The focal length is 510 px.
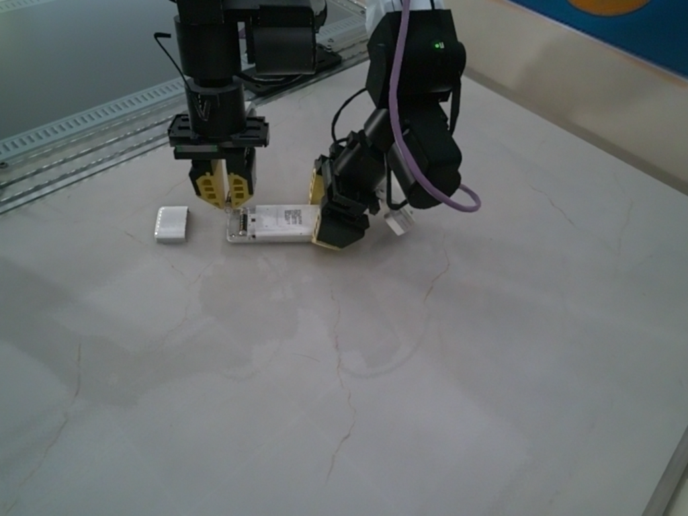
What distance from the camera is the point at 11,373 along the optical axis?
489 millimetres

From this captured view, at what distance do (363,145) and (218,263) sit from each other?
0.723ft

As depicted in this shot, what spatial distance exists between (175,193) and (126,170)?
0.08 m

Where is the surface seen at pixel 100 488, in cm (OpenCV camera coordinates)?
(-20.8, 19.6, 43.3)

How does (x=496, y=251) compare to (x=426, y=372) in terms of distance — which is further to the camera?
(x=496, y=251)

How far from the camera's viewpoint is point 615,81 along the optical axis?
2.738 feet

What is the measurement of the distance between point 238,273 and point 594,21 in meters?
0.69

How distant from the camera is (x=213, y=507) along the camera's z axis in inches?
17.01

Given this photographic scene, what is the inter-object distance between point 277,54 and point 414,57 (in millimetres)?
125

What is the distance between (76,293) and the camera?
55.6cm

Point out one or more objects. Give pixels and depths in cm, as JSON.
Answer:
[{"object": "white remote control", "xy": [291, 227], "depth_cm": 62.6}]

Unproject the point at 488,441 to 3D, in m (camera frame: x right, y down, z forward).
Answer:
(0.141, 0.179, 0.496)

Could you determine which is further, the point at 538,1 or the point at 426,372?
the point at 538,1

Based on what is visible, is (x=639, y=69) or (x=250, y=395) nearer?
(x=250, y=395)

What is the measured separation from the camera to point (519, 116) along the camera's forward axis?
886mm

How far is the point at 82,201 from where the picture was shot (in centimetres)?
64.5

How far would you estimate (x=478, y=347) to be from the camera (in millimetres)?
566

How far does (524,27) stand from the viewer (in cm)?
89.6
